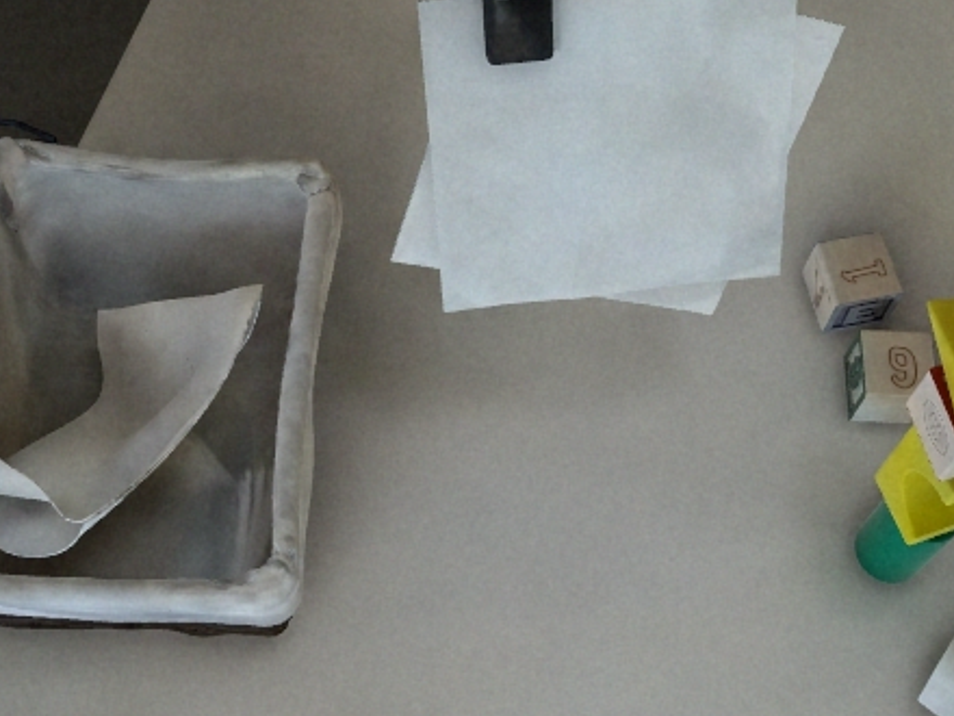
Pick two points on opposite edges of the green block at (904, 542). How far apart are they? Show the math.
Physical span ≈ 2.8 cm
Edge pixels: (874, 511), (926, 564)
Span in the image = sqrt((926 - 874)^2 + (564 - 511)^2) = 74 px
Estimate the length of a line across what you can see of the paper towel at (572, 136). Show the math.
Physical span ≈ 12.4 cm
Edge pixels: (429, 134), (793, 141)
Span in the image = sqrt((793 - 429)^2 + (141 - 134)^2) = 364 px
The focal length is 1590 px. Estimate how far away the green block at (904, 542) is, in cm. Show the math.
Distance from the camera = focal length * physical span / span in the image = 1590 * 2.8 / 74 = 60.2 cm
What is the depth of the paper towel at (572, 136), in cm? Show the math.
Distance from the camera = focal length * physical span / span in the image = 1590 * 12.4 / 364 = 54.2 cm
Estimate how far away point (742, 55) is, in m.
0.520
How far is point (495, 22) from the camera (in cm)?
50.0
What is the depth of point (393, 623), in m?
0.630
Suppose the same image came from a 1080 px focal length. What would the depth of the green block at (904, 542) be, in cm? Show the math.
Distance from the camera = focal length * physical span / span in the image = 1080 * 2.8 / 74 = 40.9 cm
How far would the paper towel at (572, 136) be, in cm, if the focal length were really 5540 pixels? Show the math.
Distance from the camera = focal length * physical span / span in the image = 5540 * 12.4 / 364 = 188.7 cm
